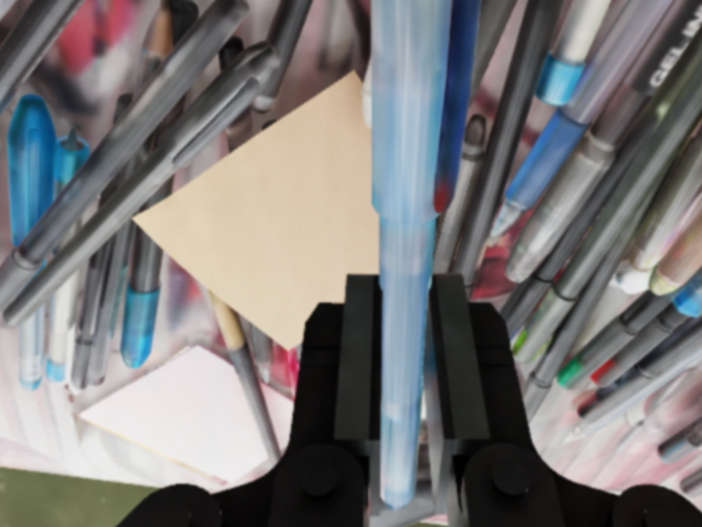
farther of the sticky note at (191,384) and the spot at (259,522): The sticky note at (191,384)
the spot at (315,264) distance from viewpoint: 22 cm
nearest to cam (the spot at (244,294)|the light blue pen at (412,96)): The light blue pen at (412,96)
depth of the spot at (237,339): 25 cm
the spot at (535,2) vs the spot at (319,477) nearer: The spot at (319,477)
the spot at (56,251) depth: 22 cm
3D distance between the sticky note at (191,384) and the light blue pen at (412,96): 22 cm
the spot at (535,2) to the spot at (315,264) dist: 11 cm
